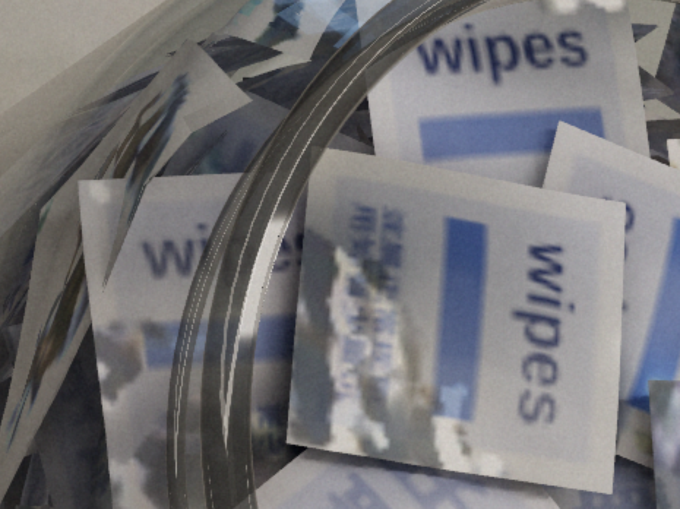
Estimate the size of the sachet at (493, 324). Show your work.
True size ≈ 5.6 cm
Edges: (298, 295), (619, 343)
Size in pixels = sqrt((619 - 298)^2 + (343 - 295)^2) = 325 px
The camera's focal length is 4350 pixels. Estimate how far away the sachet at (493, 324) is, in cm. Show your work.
Distance = focal length * true size / size in pixels = 4350 * 5.6 / 325 = 75.0 cm
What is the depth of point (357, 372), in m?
0.720
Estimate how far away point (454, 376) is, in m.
0.722
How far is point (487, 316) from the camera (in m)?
0.726
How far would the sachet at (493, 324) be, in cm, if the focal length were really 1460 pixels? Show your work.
Distance = focal length * true size / size in pixels = 1460 * 5.6 / 325 = 25.2 cm
